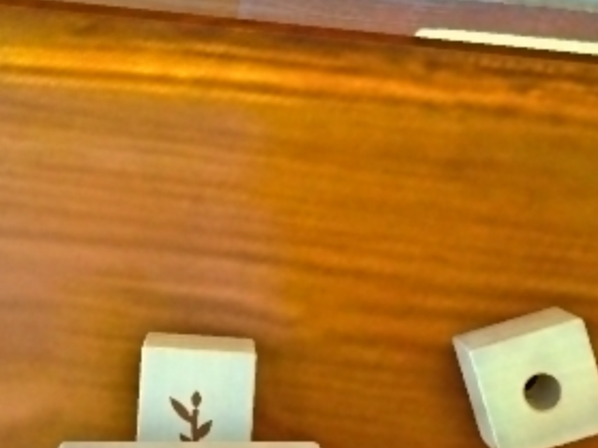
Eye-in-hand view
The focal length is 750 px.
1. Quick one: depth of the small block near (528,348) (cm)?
20.6 cm, roughly.
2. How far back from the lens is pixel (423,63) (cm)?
I'd estimate 21.0 cm.
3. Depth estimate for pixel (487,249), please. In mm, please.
It's 218 mm away.
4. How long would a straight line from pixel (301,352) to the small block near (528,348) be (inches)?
Best guess: 2.3 in.
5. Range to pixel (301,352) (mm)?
Its depth is about 215 mm.
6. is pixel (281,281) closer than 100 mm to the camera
Nope
